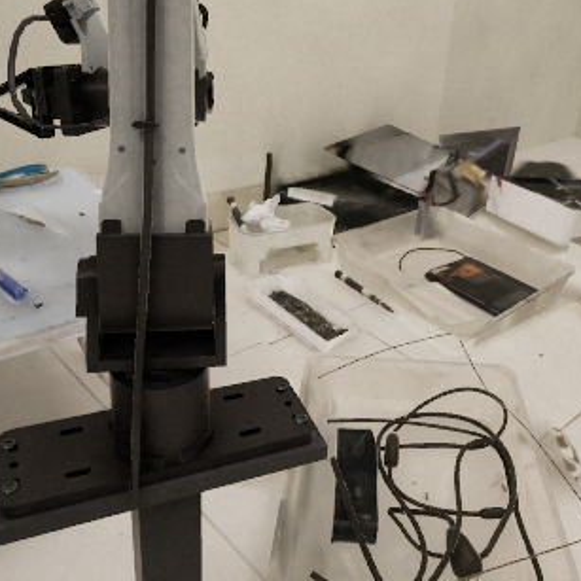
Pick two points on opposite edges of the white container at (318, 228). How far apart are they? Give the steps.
Actual span ≈ 20.2 cm
Opposite edges: (229, 247), (332, 228)
Apparent span = √((332 - 229)² + (247 - 228)²) = 105 px
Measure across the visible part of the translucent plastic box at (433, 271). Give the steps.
Actual span ≈ 39.5 cm
Opposite edges: (344, 231), (532, 315)
Apparent span = √((532 - 344)² + (315 - 231)²) = 206 px
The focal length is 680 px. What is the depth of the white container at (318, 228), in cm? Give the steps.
Depth = focal length · actual span / apparent span = 680 · 20.2 / 105 = 130.8 cm
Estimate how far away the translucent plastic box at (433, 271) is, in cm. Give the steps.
Depth = focal length · actual span / apparent span = 680 · 39.5 / 206 = 130.4 cm
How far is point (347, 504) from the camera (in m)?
0.732
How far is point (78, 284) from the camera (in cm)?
40.4
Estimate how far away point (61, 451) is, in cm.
43.0
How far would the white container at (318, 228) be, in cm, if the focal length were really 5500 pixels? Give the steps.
Depth = focal length · actual span / apparent span = 5500 · 20.2 / 105 = 1058.1 cm
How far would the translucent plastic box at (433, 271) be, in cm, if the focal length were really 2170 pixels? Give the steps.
Depth = focal length · actual span / apparent span = 2170 · 39.5 / 206 = 416.1 cm
